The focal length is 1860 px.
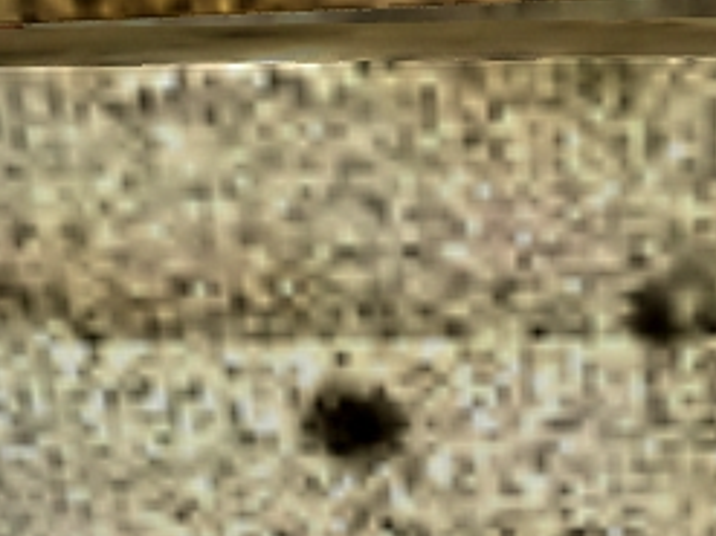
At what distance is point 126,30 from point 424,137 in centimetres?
1.6

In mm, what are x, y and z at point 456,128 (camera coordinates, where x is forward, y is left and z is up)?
(79, -4, 6)

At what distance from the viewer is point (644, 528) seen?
0.277ft

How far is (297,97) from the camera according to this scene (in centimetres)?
8.0

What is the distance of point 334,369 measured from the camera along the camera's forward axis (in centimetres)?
8.4

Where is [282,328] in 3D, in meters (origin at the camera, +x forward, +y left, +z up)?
(0.083, 0.003, -0.003)

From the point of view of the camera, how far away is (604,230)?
0.080m

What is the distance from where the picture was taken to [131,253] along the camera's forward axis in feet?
0.273

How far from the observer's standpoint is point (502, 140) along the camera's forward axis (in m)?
0.079

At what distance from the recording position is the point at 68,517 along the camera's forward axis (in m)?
0.088

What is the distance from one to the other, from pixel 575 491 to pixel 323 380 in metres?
0.012

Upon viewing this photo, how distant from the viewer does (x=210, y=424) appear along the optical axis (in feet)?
0.280

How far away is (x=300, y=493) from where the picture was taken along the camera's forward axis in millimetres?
86

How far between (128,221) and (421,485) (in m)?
0.018

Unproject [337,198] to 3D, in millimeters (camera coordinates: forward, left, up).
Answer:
(81, 1, 3)
